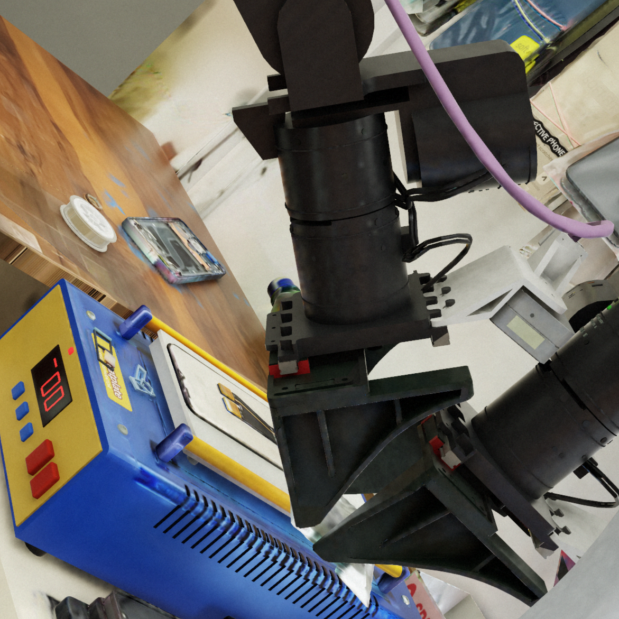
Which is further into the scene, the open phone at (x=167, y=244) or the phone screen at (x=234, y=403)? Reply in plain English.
Measured from the camera, the farther of the open phone at (x=167, y=244) and the phone screen at (x=234, y=403) is the open phone.

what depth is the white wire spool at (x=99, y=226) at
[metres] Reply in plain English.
From the lens, the white wire spool at (x=99, y=226) is about 1.065 metres away.

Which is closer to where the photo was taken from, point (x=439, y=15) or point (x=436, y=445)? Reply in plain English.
Depth-wise, of point (x=439, y=15) and point (x=436, y=445), the nearer is point (x=436, y=445).

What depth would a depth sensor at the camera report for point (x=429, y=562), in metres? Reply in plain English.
From where the picture was taken, point (x=429, y=562) is about 0.701 metres away.

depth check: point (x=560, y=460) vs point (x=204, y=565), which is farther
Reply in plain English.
Of point (x=560, y=460) and point (x=204, y=565), the camera is farther from point (x=204, y=565).

